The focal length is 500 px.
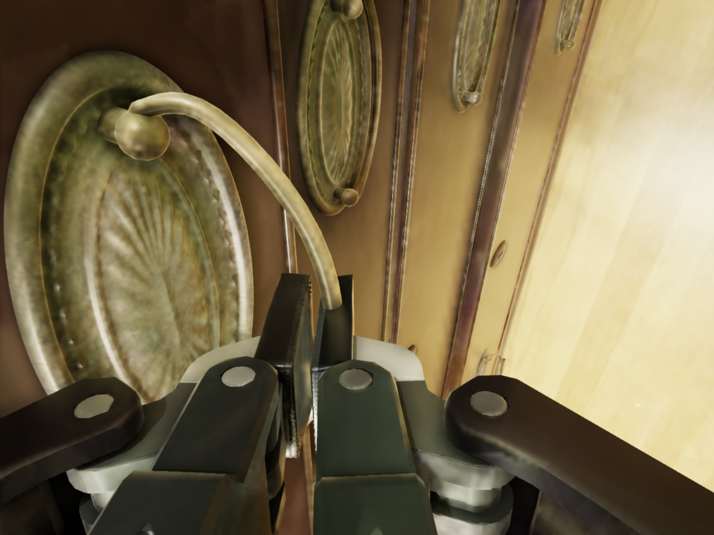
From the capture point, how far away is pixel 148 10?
0.084 metres

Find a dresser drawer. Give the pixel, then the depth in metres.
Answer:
(452,122), 0.344 metres

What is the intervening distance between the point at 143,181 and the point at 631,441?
1104 millimetres

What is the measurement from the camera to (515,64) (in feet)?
1.344

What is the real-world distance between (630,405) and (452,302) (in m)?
0.616

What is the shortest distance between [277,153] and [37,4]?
0.199 feet

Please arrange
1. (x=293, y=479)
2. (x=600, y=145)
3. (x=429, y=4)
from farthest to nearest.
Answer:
(x=600, y=145)
(x=429, y=4)
(x=293, y=479)

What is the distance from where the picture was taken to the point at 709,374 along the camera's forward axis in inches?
32.08

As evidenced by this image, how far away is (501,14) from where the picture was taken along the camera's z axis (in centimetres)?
35.0

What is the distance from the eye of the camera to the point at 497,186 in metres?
0.474

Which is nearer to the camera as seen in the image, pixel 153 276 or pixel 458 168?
pixel 153 276

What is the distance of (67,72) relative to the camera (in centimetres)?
7.6

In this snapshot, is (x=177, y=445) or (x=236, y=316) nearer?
(x=177, y=445)

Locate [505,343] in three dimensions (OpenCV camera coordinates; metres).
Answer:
(0.258, 0.131, 0.874)

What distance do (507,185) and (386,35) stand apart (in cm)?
28.7

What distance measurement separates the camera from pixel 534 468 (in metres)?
0.061

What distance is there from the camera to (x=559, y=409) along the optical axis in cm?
6.8

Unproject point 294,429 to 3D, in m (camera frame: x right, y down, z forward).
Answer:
(-0.011, 0.029, 0.089)
